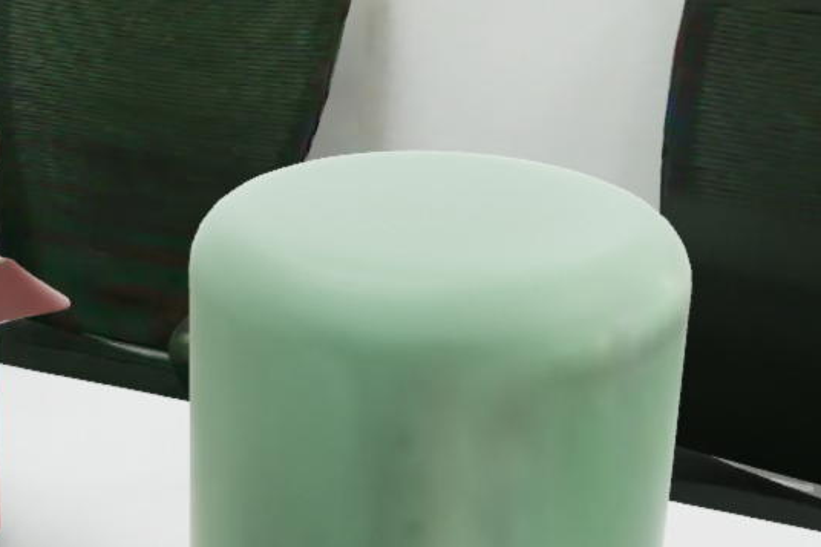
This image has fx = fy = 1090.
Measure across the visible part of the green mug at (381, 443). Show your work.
Physical span ≈ 7.4 cm
Opposite edges: (189, 443), (675, 443)
Apparent span = 675 - 189 = 486 px
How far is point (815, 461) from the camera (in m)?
1.051
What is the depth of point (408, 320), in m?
0.140
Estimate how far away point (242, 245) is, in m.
0.154
